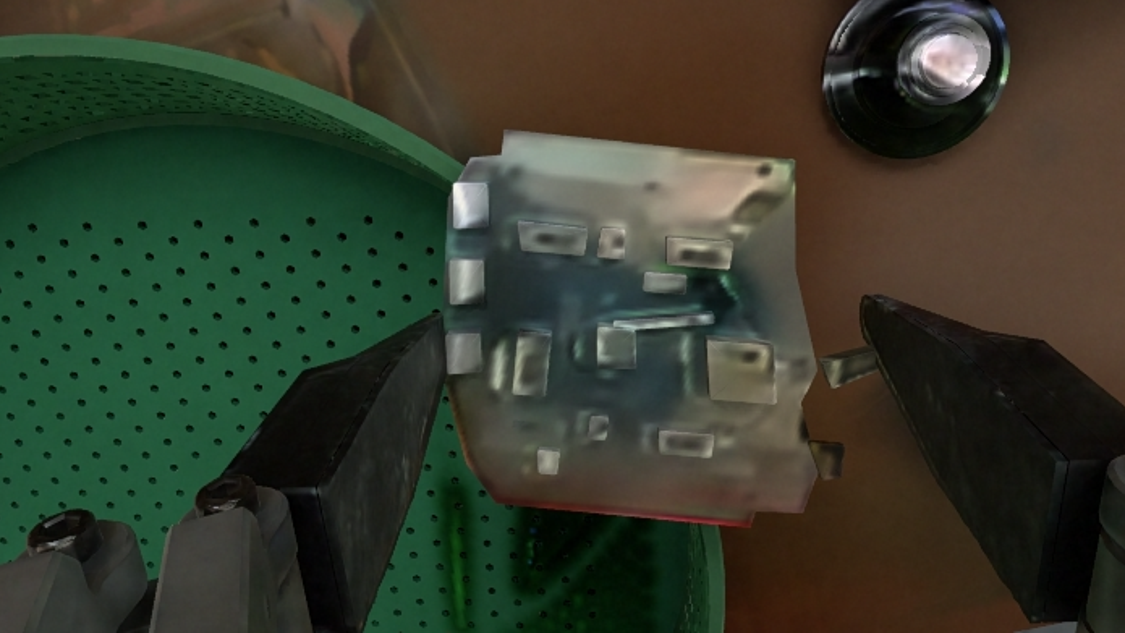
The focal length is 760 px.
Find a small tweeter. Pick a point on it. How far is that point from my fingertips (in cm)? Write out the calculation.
Where the fingertips would meet: at (653, 309), depth ≈ 14.0 cm
Small tweeter: at (941, 52), depth ≈ 17.3 cm
Ahead = object depth - fingertip depth = 17.3 - 14.0 = 3.3 cm
Right of the fingertips ≈ 6.8 cm
Down from the fingertips ≈ -5.5 cm
Straight-line distance = sqrt(ahead^2 + right^2 + down^2) = sqrt(3.3^2 + 6.8^2 + (-5.5)^2) = 9.3 cm
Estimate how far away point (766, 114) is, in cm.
19.3
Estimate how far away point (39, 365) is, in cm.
22.2
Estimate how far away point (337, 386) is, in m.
0.097
